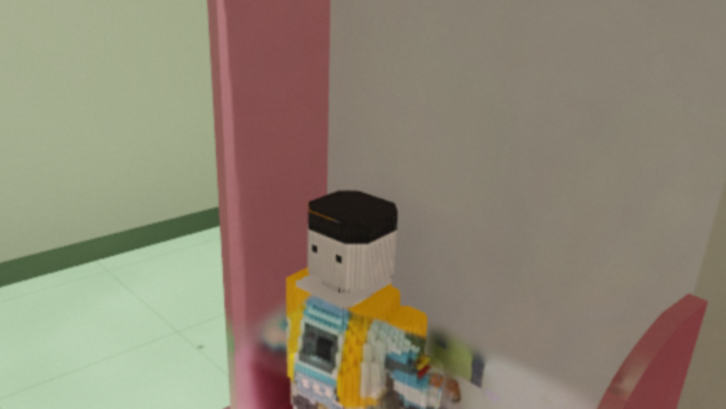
In camera coordinates, the spot at pixel (436,399) has a depth of 0.731 metres.
In camera coordinates, the spot at pixel (349,359) has a depth of 0.705 metres.
In camera coordinates, the spot at pixel (347,236) has a depth of 0.670 metres.
In camera coordinates, the spot at pixel (310,311) has a depth of 0.717 metres.
